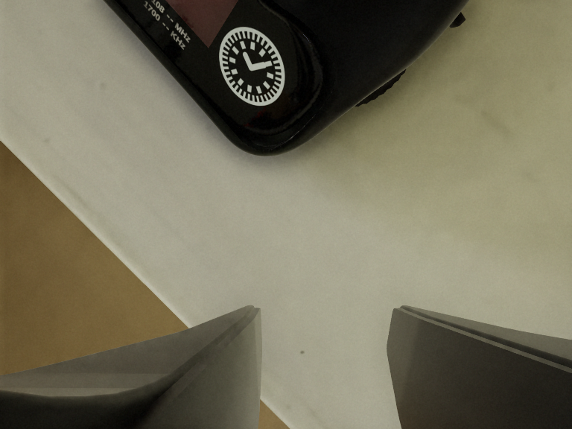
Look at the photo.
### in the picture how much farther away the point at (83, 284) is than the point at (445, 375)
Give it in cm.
26

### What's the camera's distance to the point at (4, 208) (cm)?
33

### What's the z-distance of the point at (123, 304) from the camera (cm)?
33

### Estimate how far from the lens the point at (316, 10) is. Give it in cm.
12

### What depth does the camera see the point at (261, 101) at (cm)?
13

